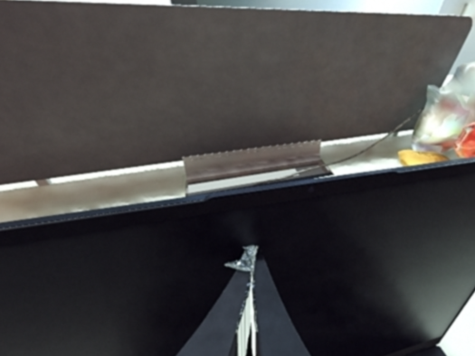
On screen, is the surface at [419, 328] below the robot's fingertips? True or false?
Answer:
True
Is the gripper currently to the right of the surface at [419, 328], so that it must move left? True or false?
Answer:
False
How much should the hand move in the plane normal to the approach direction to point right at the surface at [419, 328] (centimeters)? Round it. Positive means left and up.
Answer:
(-16, -14)
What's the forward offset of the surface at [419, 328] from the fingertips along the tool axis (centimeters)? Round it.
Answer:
4
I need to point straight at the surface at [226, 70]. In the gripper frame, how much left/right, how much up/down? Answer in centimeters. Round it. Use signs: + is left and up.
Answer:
(8, 10)
